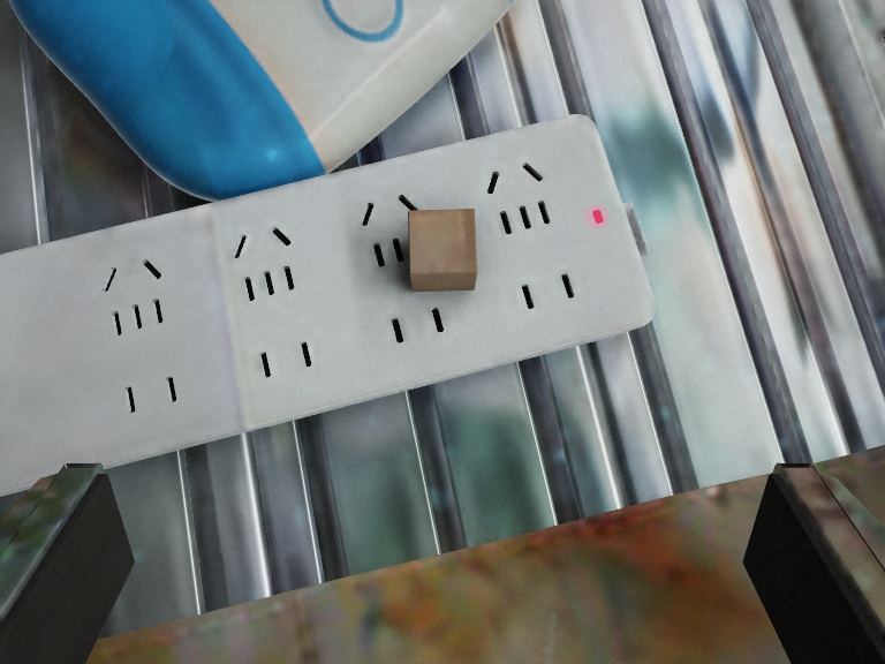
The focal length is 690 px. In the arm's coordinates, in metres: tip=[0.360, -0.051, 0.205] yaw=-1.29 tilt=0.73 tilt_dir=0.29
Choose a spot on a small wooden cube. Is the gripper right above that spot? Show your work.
Small wooden cube: at (437, 261)
Spot straight below the gripper: (442, 458)
Offset right in the picture: about -0.001 m
Offset up in the picture: about 0.053 m
Picture right, in the arm's axes = (cos(yaw), sin(yaw)) = (cos(-1.29), sin(-1.29)) = (0.277, -0.961)
Picture up, in the arm's axes = (-sin(yaw), cos(yaw)) = (0.961, 0.277)
Move = offset right * picture right + offset up * picture up = -0.001 * (0.277, -0.961) + 0.053 * (0.961, 0.277) = (0.051, 0.016) m
Goal = tip + move = (0.360, -0.051) + (0.051, 0.016) = (0.411, -0.035) m
Length of the move = sqrt(0.051^2 + 0.016^2) = 0.053 m
Lined up (within 0.02 m)? 0.053 >= 0.02, so no
